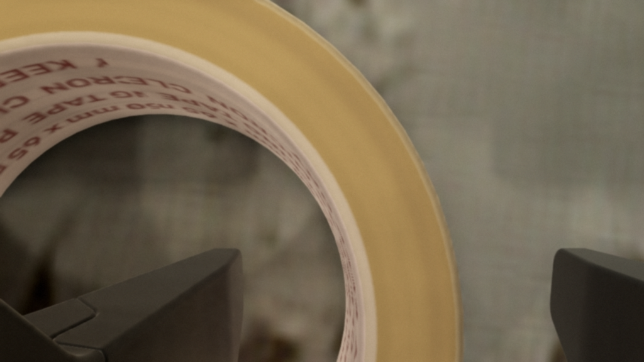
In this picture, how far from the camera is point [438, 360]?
3.6 in
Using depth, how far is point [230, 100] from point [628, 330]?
2.3 in
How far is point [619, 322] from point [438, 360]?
0.8 in
